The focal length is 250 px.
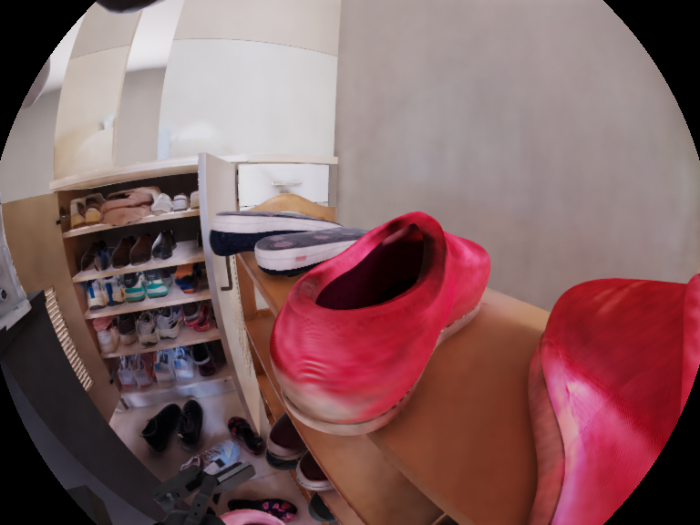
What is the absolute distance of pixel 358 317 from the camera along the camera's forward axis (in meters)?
0.093

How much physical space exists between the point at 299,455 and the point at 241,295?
0.361 meters

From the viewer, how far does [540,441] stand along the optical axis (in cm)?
7.7

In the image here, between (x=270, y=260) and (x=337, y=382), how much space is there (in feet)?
0.691

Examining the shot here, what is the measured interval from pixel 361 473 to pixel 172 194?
121.6 centimetres

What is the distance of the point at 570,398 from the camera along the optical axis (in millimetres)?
66

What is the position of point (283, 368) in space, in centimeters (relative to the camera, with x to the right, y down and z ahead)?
(-2.9, 4.6, 10.0)

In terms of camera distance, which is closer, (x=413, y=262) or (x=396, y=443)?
(x=396, y=443)

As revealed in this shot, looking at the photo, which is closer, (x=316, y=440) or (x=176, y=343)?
(x=316, y=440)

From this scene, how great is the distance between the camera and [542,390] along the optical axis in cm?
9.7

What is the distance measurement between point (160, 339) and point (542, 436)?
1.148 m

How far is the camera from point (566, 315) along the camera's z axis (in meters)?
0.095

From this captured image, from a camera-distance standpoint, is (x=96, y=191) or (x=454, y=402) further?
(x=96, y=191)

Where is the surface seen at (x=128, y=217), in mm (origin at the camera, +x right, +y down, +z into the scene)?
(-738, -150, 595)

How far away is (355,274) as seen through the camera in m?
0.181

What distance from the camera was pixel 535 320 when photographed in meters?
0.209

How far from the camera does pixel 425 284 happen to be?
0.397ft
